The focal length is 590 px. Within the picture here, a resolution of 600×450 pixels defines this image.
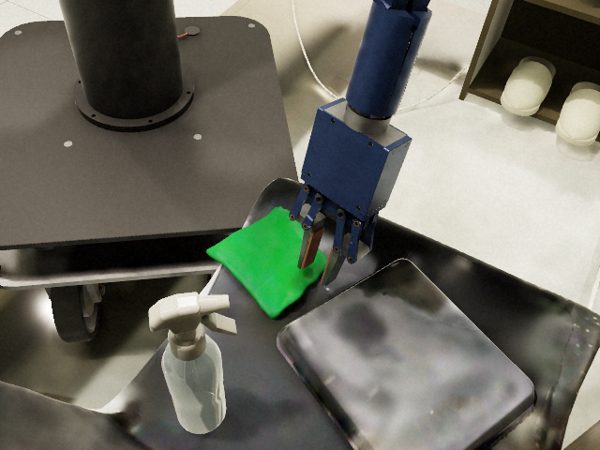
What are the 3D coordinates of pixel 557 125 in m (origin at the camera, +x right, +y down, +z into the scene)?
(0.652, -0.253, 1.504)

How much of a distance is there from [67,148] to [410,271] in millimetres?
552

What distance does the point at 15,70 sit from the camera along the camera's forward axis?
1005 millimetres

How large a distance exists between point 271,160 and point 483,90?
0.916 metres

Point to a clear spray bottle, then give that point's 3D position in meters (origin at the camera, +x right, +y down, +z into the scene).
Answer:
(203, 413), at (-0.087, 0.170, 0.535)

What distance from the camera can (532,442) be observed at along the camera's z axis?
57.9cm

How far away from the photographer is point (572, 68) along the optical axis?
1.688m

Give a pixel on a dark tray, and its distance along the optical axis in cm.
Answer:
(378, 391), 58.3 cm

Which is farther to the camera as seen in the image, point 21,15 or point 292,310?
point 21,15

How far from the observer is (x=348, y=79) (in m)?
1.668

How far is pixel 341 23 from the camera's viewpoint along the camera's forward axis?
1.839m

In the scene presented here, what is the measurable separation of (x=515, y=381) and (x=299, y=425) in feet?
0.726

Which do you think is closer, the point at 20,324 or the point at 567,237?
the point at 20,324

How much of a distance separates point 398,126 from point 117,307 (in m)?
0.844

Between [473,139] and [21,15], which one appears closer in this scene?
[473,139]

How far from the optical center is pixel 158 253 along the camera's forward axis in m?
0.904

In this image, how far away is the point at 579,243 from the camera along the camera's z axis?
1.344 metres

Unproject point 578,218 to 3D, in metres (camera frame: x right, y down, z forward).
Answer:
(0.654, -0.014, 1.390)

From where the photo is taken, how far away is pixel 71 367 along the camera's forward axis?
1.084 metres
